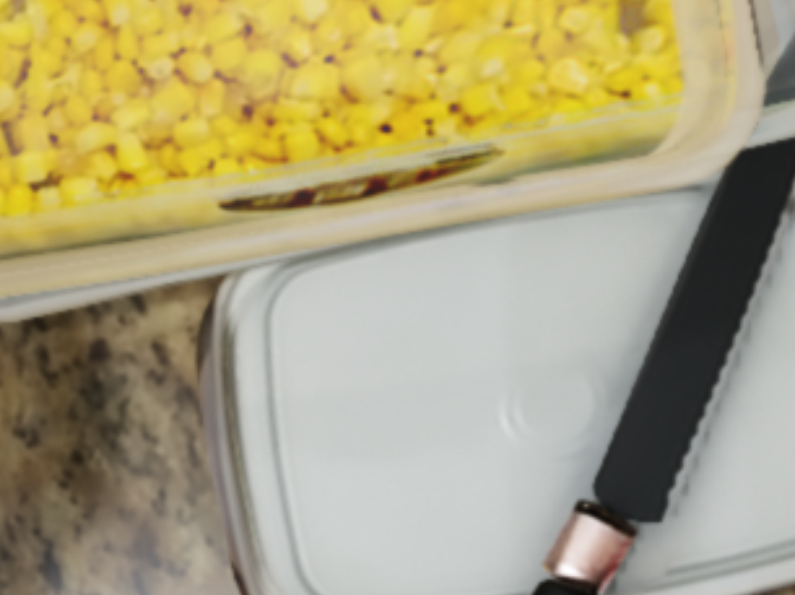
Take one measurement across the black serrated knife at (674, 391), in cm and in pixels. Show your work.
Real span ≈ 2.6 cm
Opposite edges: (636, 374), (714, 410)
Span in the image = sqrt((714 - 636)^2 + (410 - 374)^2) = 86 px
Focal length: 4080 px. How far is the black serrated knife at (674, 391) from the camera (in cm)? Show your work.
Depth = focal length * real span / span in the image = 4080 * 2.6 / 86 = 123.3 cm
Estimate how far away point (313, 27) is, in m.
1.222
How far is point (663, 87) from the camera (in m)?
1.231
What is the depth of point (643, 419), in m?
1.271
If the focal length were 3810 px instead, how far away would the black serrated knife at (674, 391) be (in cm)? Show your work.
Depth = focal length * real span / span in the image = 3810 * 2.6 / 86 = 115.2 cm
